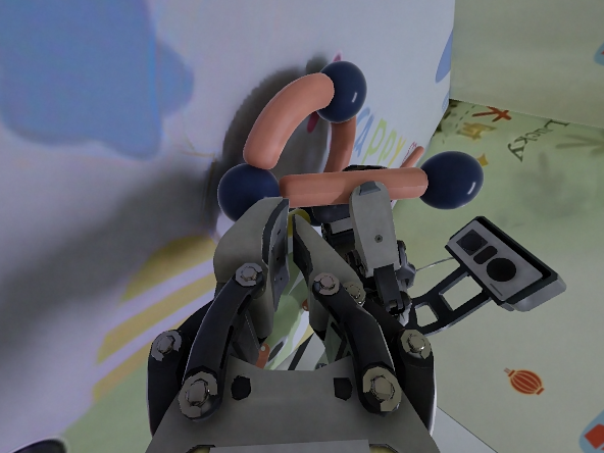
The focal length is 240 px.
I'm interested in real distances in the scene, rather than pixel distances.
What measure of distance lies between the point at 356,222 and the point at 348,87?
80 millimetres

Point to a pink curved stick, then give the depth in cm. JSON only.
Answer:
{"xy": [292, 98], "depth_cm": 12.2}

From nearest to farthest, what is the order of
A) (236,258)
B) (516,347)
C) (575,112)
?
(236,258) < (575,112) < (516,347)

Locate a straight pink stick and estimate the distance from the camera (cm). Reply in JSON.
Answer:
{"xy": [323, 186], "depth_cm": 13.3}

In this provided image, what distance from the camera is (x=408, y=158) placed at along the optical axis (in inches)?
19.44

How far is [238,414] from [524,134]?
2.450 ft

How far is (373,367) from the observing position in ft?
0.201

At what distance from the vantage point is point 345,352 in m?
0.074

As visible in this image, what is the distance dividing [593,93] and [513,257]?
0.442m

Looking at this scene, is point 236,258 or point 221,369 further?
point 236,258

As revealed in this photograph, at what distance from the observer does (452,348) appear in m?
0.646

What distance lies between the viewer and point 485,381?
61.8cm

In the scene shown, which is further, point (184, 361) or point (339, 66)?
point (339, 66)

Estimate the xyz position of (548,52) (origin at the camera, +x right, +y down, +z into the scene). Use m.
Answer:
(0.329, -0.233, 0.339)

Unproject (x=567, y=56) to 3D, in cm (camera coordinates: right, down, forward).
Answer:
(34.8, -22.4, 33.4)

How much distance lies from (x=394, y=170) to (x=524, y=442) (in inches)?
33.31

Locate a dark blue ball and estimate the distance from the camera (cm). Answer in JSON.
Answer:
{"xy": [353, 83], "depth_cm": 14.4}

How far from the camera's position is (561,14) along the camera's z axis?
284mm

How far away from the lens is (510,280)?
17.0 cm

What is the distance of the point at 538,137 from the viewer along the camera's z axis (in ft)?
1.780
